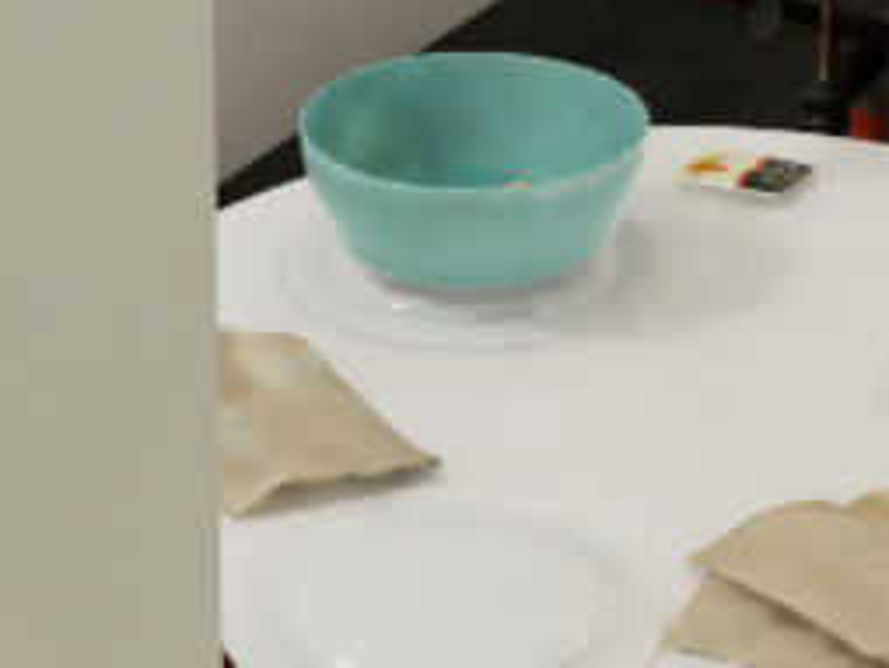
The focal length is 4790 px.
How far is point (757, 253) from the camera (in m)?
2.40
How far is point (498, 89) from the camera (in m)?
2.43
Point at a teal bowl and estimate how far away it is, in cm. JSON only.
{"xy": [369, 148], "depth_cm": 240.6}
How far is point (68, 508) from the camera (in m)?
0.88
